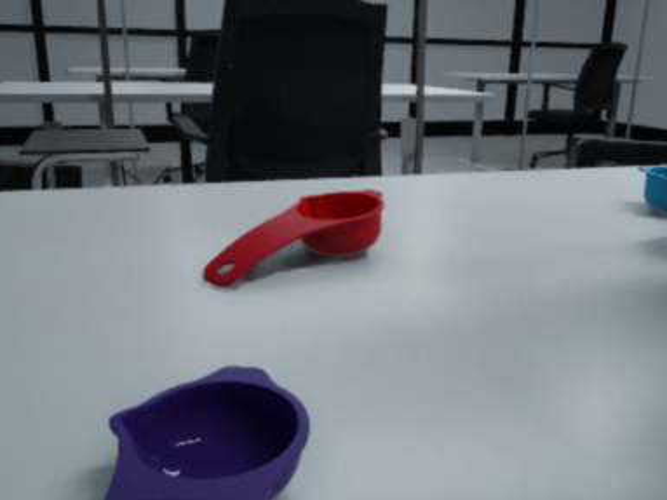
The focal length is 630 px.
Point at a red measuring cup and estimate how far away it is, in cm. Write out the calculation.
Location: (333, 236)
Edges: (219, 252), (381, 212)
Size in the image = sqrt((381 - 219)**2 + (252 - 212)**2) = 167 px
Physical size ~ 10.3 cm
Distance from the camera = focal length * physical size / size in the image = 630 * 10.3 / 167 = 38.9 cm
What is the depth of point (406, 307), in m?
0.333
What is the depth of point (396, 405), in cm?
24.0
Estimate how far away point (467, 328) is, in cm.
30.9
